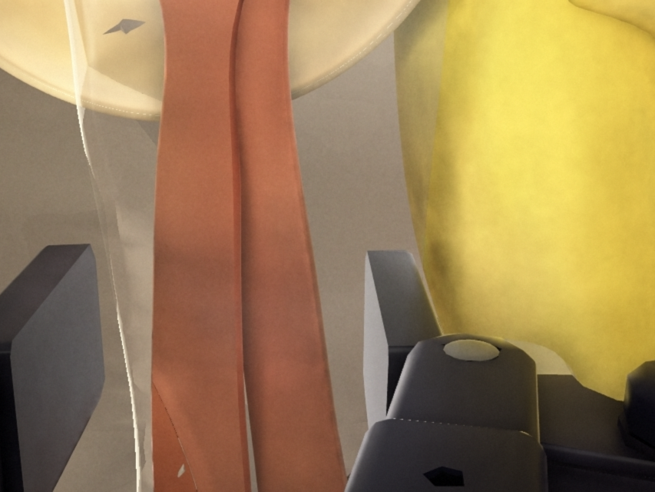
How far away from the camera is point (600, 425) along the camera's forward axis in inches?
3.17

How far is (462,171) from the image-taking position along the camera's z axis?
12.7 centimetres

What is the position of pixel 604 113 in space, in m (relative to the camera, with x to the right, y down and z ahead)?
(0.036, -0.017, 0.120)

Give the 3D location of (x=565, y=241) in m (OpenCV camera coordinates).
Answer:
(0.031, -0.001, 0.122)

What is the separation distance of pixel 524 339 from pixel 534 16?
43mm

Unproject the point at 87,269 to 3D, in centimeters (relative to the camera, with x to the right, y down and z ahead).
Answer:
(-3.2, 0.3, 12.1)

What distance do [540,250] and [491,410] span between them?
56 mm

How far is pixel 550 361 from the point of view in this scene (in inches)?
3.71

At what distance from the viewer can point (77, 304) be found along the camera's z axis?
0.115 m

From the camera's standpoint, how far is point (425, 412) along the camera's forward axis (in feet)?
0.231

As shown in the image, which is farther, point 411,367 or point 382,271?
point 382,271

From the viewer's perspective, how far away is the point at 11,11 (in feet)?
0.436

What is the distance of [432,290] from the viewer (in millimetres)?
143

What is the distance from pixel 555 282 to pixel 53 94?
7.4cm

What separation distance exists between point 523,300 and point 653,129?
28 millimetres

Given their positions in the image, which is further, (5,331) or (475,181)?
(475,181)

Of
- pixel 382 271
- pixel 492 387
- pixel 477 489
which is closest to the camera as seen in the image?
pixel 477 489

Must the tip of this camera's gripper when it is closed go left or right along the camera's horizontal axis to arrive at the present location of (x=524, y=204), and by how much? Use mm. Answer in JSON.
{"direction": "right", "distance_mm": 39}

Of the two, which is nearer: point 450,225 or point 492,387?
point 492,387

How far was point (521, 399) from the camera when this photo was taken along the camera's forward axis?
0.239 ft

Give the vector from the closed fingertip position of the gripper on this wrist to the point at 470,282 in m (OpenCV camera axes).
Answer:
(0.033, -0.005, 0.001)

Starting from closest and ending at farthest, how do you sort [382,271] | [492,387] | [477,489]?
[477,489]
[492,387]
[382,271]

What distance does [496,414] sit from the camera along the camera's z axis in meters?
0.070

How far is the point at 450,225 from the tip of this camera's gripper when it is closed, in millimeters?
33
